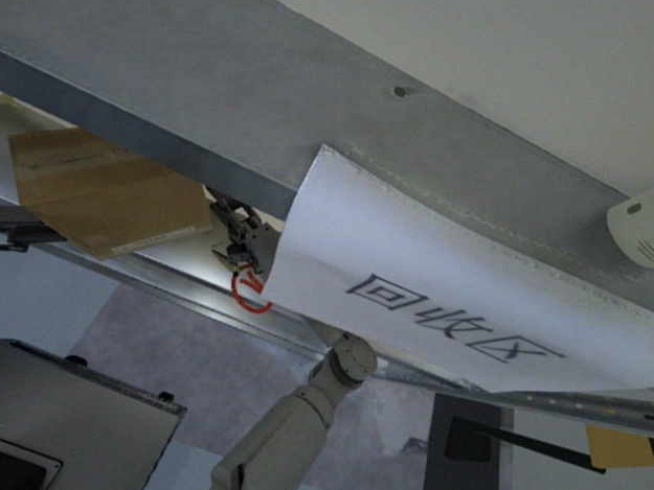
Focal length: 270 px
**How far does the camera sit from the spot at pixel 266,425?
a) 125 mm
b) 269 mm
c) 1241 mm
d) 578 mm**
b)

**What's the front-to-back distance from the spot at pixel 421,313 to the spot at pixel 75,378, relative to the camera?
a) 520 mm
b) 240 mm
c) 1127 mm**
a)

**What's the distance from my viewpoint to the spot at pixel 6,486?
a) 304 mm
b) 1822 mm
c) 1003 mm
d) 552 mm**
d)

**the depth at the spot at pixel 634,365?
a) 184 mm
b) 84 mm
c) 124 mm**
a)

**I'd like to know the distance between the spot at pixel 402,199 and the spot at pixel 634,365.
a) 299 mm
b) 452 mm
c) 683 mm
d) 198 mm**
d)

